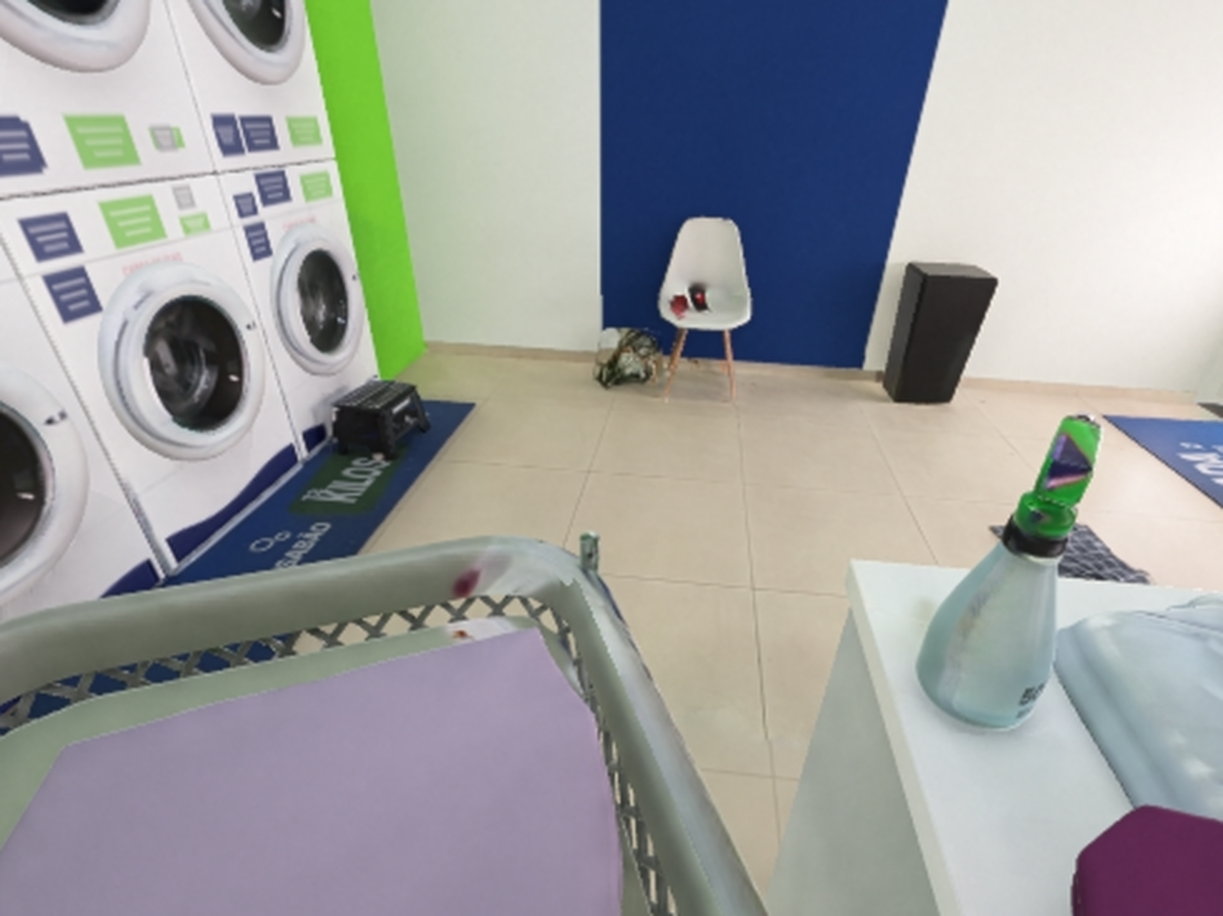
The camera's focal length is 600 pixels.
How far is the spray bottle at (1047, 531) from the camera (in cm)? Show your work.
True size ≈ 22.0 cm
Edges: (955, 718), (1101, 425)
Size in pixels = √((1101 - 955)² + (718 - 425)²) = 327 px
Distance from the camera = focal length · true size / size in pixels = 600 · 22.0 / 327 = 40.4 cm
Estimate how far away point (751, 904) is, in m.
0.38
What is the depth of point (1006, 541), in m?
0.40
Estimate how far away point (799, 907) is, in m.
0.74
